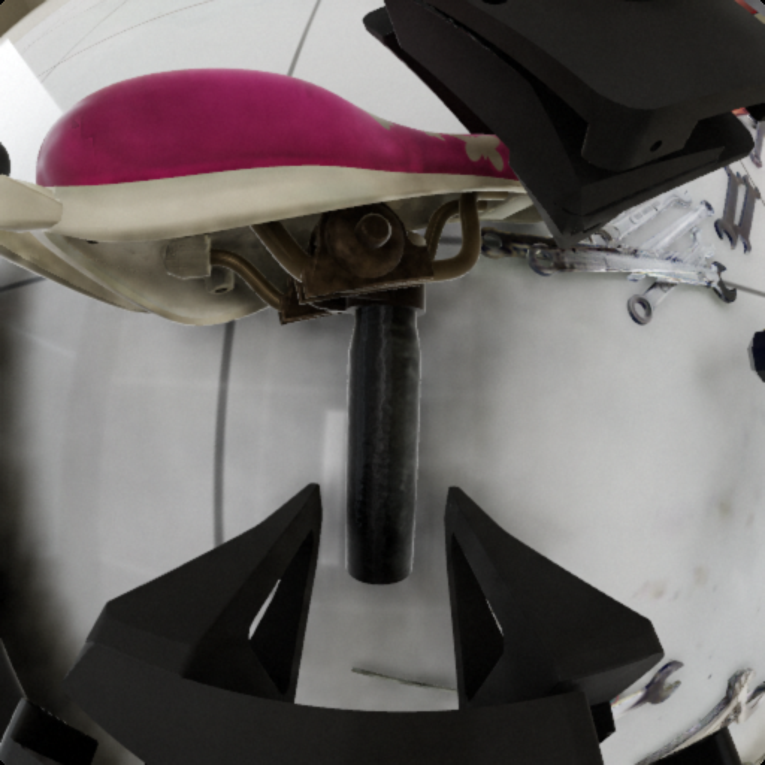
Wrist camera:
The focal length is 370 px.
Which one's nearer to the gripper jaws — the surface at x=659, y=257 or the dark open-ended spanner seen at x=732, y=180? Return JSON.
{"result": "surface at x=659, y=257"}
Does the TCP fall short of the surface at x=227, y=280 after 7 centimetres along its heading? Return JSON.
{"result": false}
In order to align with the surface at x=227, y=280, should the arm translate left or right? Return JSON.
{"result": "left"}
